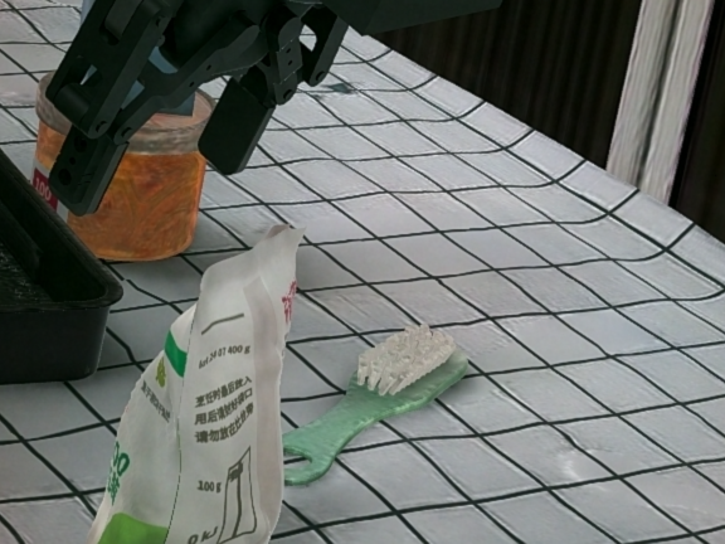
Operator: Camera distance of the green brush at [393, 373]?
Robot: Around 96.7 cm
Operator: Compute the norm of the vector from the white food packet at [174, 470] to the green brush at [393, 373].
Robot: Around 27.7 cm
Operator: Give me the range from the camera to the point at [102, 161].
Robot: Around 86.7 cm
